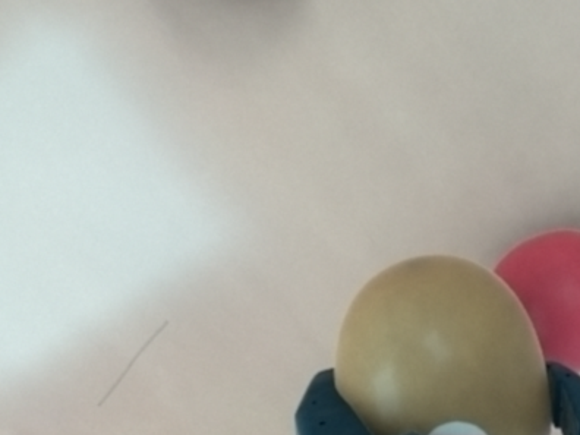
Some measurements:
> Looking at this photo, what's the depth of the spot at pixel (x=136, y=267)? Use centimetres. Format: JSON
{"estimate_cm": 26.0}
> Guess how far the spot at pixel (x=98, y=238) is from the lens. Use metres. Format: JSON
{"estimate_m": 0.262}
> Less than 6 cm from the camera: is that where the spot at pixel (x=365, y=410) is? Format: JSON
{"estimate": false}
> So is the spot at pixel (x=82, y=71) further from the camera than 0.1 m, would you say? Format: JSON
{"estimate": true}
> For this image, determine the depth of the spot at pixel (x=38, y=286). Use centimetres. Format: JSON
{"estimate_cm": 28.2}
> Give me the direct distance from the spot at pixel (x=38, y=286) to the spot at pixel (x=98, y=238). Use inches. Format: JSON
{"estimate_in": 1.6}
